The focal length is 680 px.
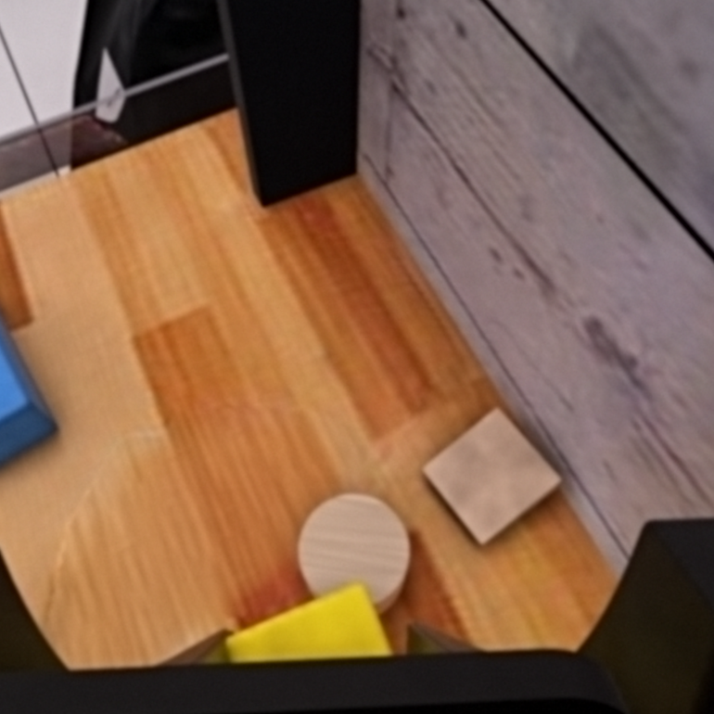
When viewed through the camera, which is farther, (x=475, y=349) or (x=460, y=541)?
(x=475, y=349)

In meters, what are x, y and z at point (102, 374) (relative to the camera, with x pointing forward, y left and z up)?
(0.246, 0.093, -0.006)

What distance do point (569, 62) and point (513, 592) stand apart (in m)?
0.152

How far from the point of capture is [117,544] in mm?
219

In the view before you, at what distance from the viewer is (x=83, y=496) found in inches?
8.89

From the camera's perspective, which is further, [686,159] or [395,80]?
[395,80]

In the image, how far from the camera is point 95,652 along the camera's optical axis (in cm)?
20.5

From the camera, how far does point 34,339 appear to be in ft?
0.829

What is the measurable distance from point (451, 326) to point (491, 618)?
3.94 inches

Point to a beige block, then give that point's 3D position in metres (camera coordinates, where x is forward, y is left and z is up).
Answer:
(499,495), at (0.211, -0.043, -0.042)

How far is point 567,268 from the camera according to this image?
164 mm

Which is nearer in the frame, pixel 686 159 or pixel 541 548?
pixel 686 159

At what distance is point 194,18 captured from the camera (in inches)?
31.66

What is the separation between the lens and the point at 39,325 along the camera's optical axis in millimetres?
256

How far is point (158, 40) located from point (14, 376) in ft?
2.515

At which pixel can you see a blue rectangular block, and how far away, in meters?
[5,406], 0.211 meters

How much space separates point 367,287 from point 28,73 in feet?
4.773

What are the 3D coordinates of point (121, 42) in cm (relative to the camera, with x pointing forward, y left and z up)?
(95.4, 34.0, 45.6)

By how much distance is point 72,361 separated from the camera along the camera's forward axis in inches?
9.78
